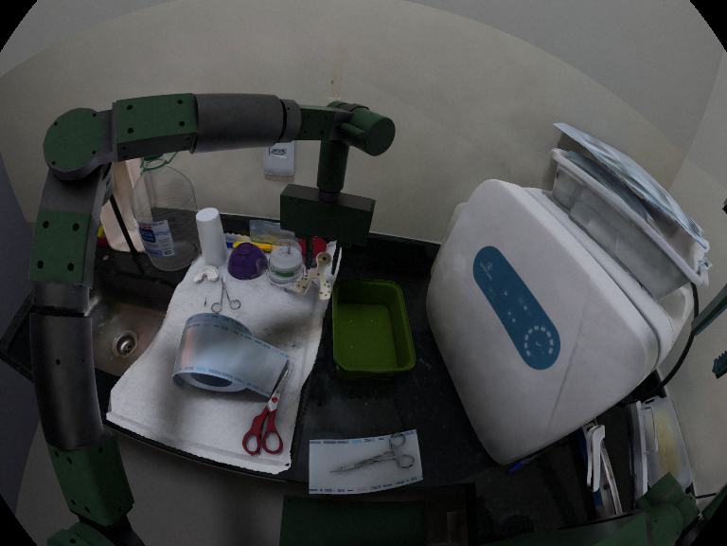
<question>What depth would a depth sensor at the camera report for the cream y-shaped holder at x=318, y=272, in centimetres? Answer in JSON.</question>
<answer>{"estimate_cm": 55.1}</answer>
<question>For this photo, is the white blue pouch roll at x=232, y=357 or the clear water jug at x=157, y=222 closer to the camera? Answer in JSON.</question>
<answer>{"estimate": "white blue pouch roll"}</answer>
<question>Estimate the camera's range to the white sterilizer at x=569, y=357. [centimetres] Answer in JSON.</question>
<answer>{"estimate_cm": 27.3}</answer>
